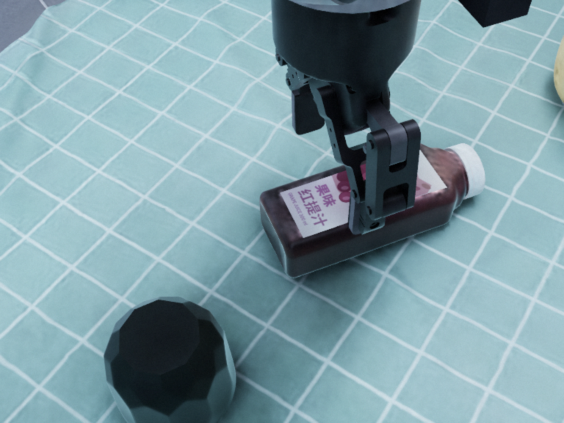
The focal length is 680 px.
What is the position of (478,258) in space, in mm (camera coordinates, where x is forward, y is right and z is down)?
(489, 141, 33)

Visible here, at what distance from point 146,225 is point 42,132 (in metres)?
0.14

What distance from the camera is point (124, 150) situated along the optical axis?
22.05 inches

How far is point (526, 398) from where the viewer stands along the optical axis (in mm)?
426

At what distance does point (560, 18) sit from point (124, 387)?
1.723 feet

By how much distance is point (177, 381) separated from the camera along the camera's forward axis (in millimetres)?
375

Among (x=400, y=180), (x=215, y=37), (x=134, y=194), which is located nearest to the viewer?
(x=400, y=180)

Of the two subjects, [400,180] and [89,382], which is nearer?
[400,180]

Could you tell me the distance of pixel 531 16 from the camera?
2.136 feet

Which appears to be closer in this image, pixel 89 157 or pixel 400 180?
pixel 400 180

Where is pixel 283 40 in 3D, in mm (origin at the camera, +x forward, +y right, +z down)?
(339, 1, -85)

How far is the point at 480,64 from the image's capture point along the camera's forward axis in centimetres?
61.2

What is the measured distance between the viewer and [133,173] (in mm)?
545

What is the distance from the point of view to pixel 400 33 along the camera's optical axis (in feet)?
1.07

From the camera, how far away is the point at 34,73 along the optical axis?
0.62 m

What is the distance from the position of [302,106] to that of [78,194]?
19.7 centimetres

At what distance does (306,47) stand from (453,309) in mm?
226
